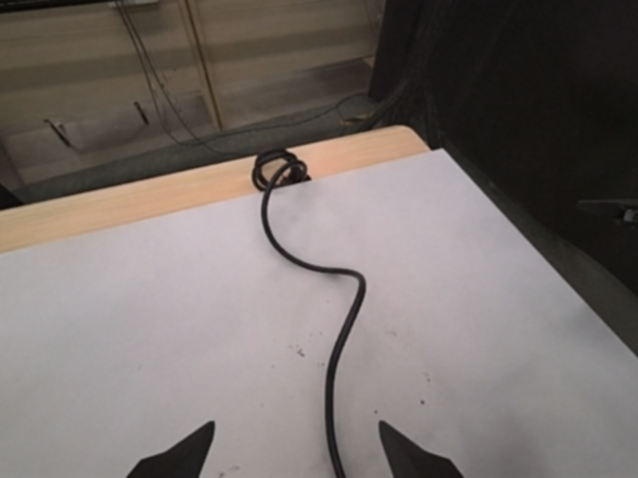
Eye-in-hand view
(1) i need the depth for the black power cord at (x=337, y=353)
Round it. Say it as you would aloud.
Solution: Twenty-two centimetres.
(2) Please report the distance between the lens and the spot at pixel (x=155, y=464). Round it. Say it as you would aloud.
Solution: Eight centimetres.
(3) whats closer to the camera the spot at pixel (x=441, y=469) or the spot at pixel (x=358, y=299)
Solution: The spot at pixel (x=441, y=469).
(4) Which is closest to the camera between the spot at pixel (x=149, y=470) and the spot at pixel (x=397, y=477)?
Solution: The spot at pixel (x=149, y=470).
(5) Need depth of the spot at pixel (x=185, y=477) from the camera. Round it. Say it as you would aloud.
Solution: Eight centimetres.
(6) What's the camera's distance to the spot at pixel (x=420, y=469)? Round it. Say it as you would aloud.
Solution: Eight centimetres.
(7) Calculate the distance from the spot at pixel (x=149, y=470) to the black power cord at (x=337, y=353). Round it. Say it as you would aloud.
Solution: Sixteen centimetres.
